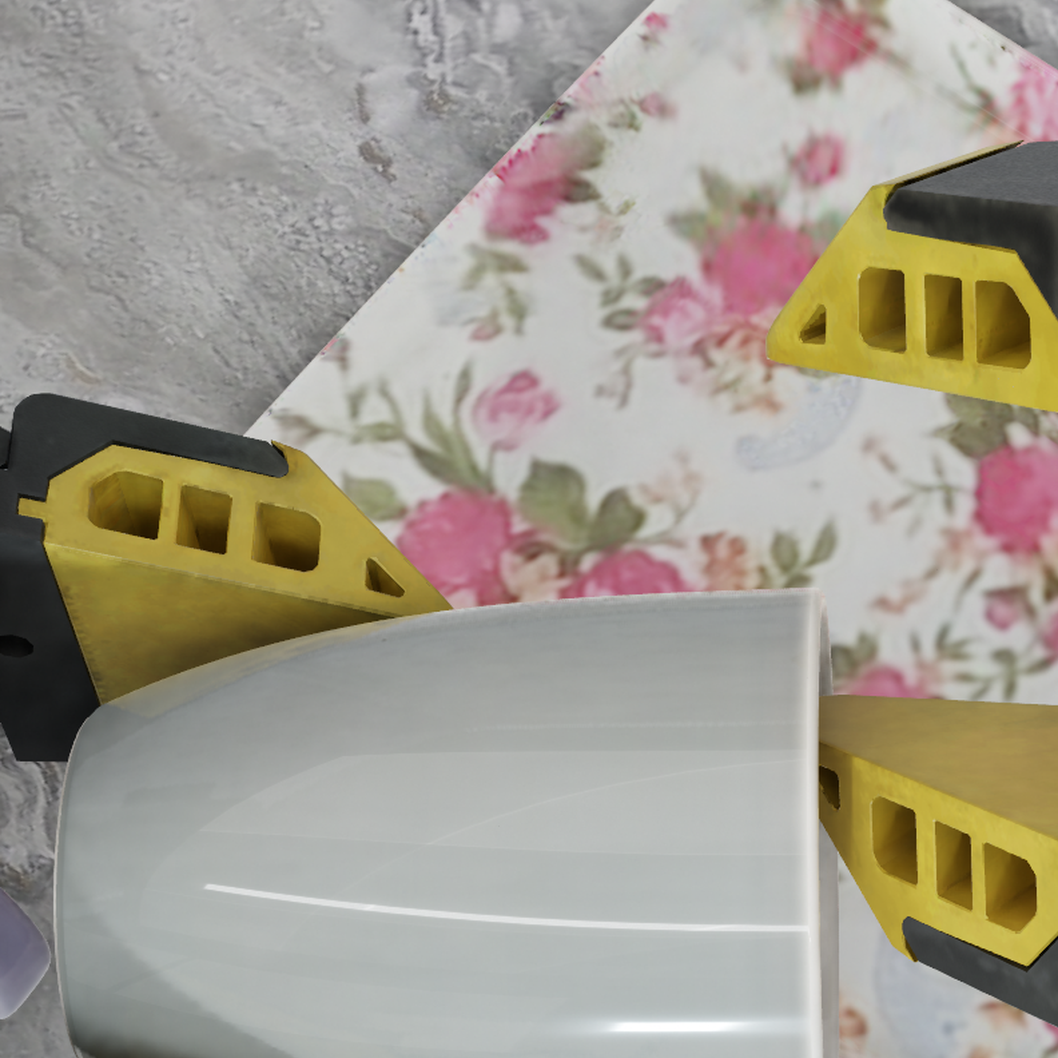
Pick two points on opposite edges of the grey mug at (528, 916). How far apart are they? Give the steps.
Actual span ≈ 10.5 cm
Opposite edges: (53, 931), (838, 907)
Span in the image = √((838 − 53)² + (931 − 907)²) = 785 px
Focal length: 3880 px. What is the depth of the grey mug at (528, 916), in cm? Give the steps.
Depth = focal length × actual span ÷ span in the image = 3880 × 10.5 ÷ 785 = 51.9 cm
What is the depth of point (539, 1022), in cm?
50.1
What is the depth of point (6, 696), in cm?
57.1
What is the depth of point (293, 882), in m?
0.503
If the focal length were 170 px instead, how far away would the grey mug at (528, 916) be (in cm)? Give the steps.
Depth = focal length × actual span ÷ span in the image = 170 × 10.5 ÷ 785 = 2.3 cm
